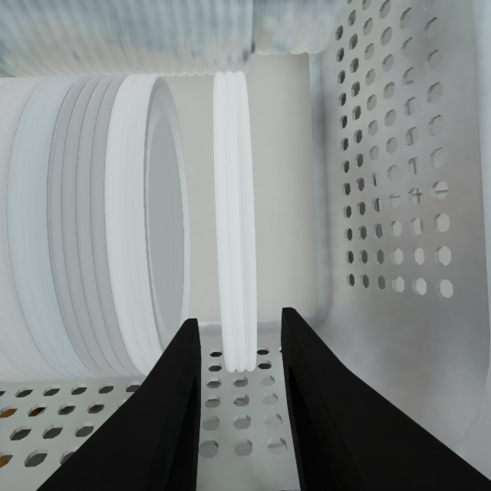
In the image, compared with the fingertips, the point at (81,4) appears higher.
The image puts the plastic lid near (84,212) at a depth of 11.6 cm.
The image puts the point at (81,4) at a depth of 14.5 cm.
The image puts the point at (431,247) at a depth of 15.3 cm.
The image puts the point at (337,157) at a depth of 22.3 cm.
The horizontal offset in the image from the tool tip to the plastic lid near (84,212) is 4.3 cm to the left.
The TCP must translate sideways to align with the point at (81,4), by 5.2 cm to the left.
